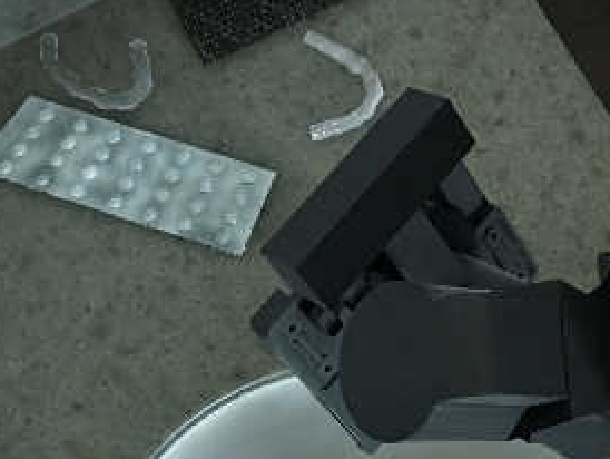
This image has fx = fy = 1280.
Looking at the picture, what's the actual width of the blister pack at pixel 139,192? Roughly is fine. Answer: 5 cm.
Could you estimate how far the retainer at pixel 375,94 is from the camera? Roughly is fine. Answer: 71 cm.
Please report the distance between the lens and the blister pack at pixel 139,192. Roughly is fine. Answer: 69 cm.
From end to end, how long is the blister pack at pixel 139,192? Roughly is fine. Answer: 15 cm.
